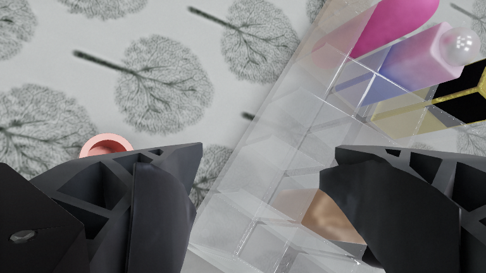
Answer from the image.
Q: Distance, please: fingertips to the spot at pixel (62, 75). (in centimeters) Say it as you would aloud.
A: twelve centimetres
Q: How long is a straight line from the fingertips to the spot at pixel (220, 143), in centimeters? Say it as you would aloud.
A: ten centimetres
Q: Give the up/down error between the gripper's forward axis and the spot at pixel (143, 11), measured in the wrist camera view. (in centimeters) Say it as you would aloud.
A: up by four centimetres
Q: The spot at pixel (143, 11) sits on which side of the fingers, left or right?
A: left
Q: how much further does the gripper need to advance to be level with the spot at pixel (143, 11)
(in centimeters) Say it as you would aloud.
A: eleven centimetres
